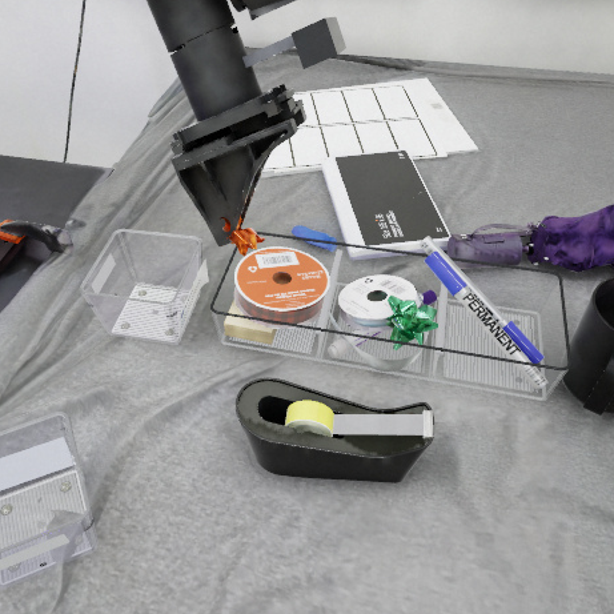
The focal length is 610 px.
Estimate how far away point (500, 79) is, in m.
1.007
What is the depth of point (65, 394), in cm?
60.4
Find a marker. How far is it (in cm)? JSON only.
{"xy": [490, 324], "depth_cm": 59.0}
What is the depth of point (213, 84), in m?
0.460
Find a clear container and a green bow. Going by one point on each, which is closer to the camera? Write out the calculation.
Clear container: at (139, 293), depth ~ 69.1 cm
Green bow: at (404, 320), depth ~ 57.7 cm
Depths: 57.7 < 69.1
Answer: green bow
